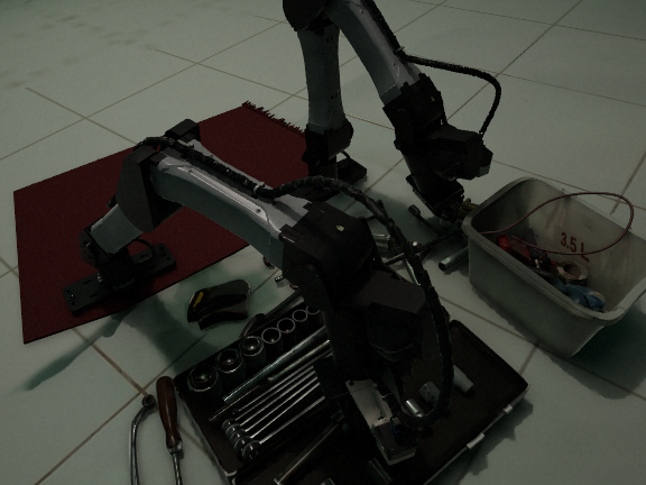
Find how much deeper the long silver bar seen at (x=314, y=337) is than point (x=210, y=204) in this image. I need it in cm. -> Around 27.0 cm.
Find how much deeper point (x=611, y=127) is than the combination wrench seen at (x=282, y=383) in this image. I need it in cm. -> Around 49.9 cm.
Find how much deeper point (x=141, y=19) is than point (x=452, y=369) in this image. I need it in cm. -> Around 159.6 cm.
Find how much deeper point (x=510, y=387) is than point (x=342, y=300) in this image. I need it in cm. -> Around 21.9 cm.
